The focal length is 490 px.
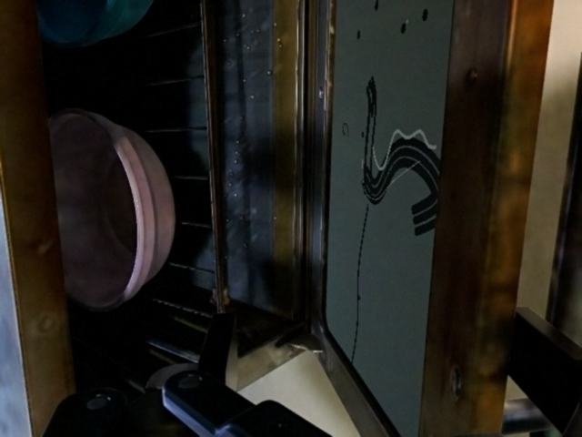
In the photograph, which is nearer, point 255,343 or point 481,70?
point 481,70

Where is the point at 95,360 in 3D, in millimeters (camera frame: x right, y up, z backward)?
(-116, -84, -288)

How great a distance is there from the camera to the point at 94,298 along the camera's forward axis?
297 millimetres

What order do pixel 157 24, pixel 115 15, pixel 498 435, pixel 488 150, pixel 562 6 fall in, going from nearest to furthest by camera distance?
pixel 498 435 → pixel 488 150 → pixel 115 15 → pixel 562 6 → pixel 157 24

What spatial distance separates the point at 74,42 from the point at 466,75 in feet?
0.674

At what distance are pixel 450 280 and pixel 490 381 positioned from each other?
3.3cm

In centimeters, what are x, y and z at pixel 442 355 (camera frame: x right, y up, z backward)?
(5.2, -4.7, -16.7)

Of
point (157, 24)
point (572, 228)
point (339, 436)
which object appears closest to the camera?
point (572, 228)

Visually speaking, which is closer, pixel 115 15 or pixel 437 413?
pixel 437 413

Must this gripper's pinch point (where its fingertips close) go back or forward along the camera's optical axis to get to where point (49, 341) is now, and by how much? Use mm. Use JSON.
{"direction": "forward", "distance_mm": 25}

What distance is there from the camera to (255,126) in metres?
0.340

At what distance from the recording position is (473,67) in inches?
5.65

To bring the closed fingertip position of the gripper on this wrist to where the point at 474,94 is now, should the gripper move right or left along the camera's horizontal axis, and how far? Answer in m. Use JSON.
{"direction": "right", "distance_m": 0.030}

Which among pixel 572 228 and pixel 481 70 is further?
pixel 572 228

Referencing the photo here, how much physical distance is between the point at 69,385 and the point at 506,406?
174 millimetres

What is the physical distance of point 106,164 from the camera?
319 mm

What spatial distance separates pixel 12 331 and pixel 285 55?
220mm

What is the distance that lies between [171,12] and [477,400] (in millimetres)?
347

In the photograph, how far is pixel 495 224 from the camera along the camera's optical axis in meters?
0.139

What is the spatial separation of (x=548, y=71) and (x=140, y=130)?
0.806 ft

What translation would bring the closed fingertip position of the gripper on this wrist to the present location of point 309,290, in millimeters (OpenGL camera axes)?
(-12, -14, -169)

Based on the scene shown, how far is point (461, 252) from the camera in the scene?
15.3 cm

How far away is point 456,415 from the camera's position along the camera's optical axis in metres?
0.159

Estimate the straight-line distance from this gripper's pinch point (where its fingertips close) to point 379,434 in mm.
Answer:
84

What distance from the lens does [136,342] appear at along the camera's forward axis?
0.309 metres

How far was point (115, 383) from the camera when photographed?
0.267m

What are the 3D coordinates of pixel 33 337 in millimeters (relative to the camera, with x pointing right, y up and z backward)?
(-101, -46, -190)
